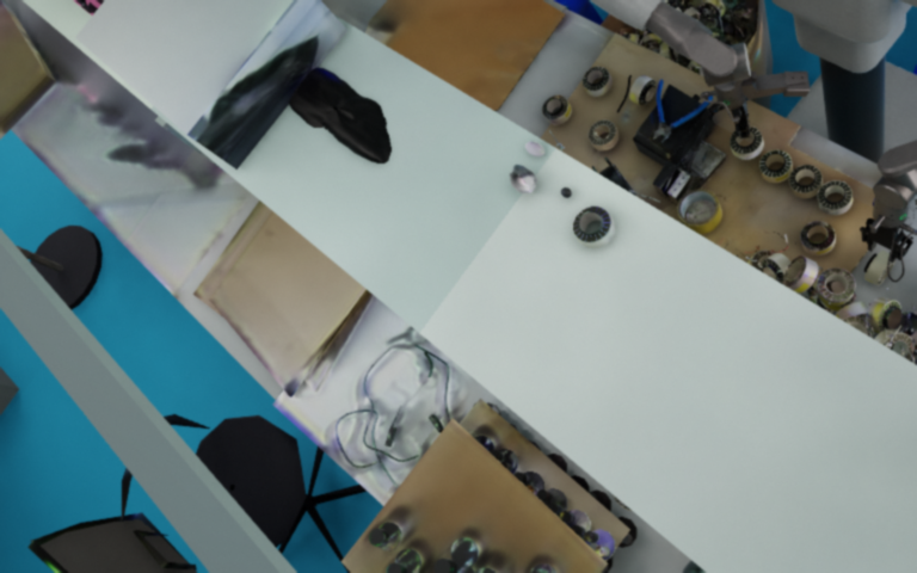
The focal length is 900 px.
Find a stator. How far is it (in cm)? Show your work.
Pixel: (875, 273)
Opposite edges: (870, 282), (886, 251)
Apparent span = √((886 - 870)² + (282 - 251)²) = 35 px
Actual span ≈ 6.6 cm
Distance = focal length × actual span / apparent span = 900 × 6.6 / 35 = 169.7 cm
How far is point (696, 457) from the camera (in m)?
1.375
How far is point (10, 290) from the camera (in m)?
1.058
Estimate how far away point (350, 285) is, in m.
2.291
